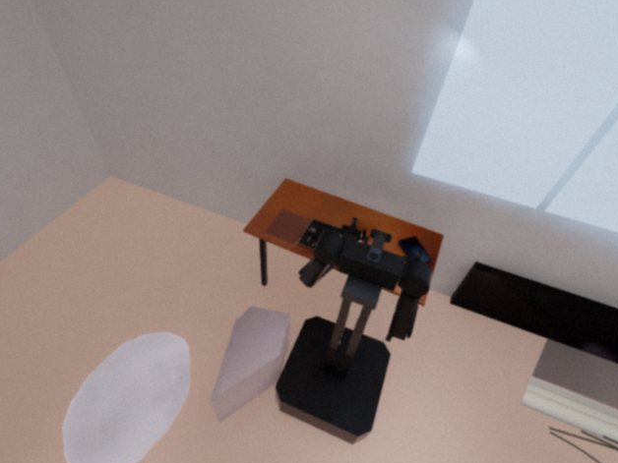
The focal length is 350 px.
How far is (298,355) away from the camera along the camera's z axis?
7.383ft

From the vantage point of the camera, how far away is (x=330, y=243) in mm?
1541

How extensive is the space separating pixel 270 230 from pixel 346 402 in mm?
1148

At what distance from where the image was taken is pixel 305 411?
6.664 ft

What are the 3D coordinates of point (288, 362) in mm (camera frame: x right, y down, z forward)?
(-128, 829, 2216)

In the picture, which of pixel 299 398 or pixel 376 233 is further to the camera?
pixel 299 398

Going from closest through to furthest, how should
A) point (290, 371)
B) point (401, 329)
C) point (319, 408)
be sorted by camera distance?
1. point (401, 329)
2. point (319, 408)
3. point (290, 371)

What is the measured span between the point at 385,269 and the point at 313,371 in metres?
1.060

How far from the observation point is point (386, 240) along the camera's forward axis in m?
1.530

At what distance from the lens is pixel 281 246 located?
2.213 metres

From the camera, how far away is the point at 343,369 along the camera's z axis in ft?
6.746

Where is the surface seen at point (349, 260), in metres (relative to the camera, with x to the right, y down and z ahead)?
(0.174, 0.122, 1.496)

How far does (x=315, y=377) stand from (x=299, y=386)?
0.364 ft

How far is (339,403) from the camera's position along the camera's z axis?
207.3 cm

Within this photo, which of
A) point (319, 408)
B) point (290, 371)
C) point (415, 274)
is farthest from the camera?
point (290, 371)

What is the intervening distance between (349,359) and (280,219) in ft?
3.226

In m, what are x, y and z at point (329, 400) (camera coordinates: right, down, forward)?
(0.120, 1.005, 2.080)

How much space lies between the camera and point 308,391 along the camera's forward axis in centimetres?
210.5

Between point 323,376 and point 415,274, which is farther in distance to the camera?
point 323,376

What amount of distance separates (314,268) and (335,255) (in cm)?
21.8

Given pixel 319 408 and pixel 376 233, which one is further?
pixel 319 408

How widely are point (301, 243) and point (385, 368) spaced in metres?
0.959

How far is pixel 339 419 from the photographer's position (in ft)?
6.614
